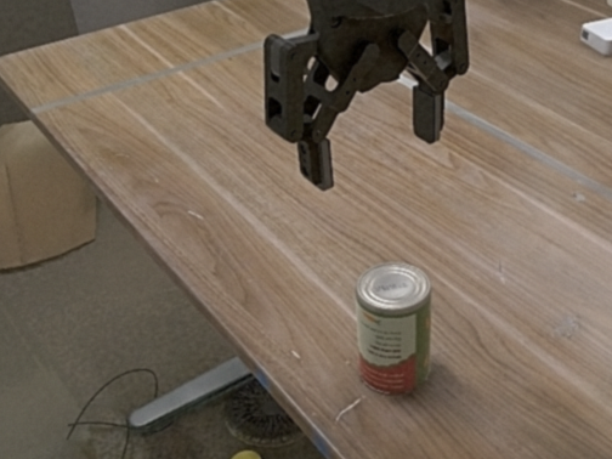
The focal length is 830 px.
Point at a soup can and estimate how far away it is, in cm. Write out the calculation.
Pixel: (397, 312)
Endpoints: (394, 262), (394, 395)
Size in the image = 395 − 262 = 133 px
True size ≈ 11.9 cm
Distance = focal length × true size ÷ size in the image = 830 × 11.9 ÷ 133 = 74.3 cm
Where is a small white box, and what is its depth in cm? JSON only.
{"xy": [610, 38], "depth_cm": 134.8}
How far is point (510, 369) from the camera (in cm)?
76.7
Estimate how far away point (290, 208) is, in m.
0.975
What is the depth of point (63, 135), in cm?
111.7
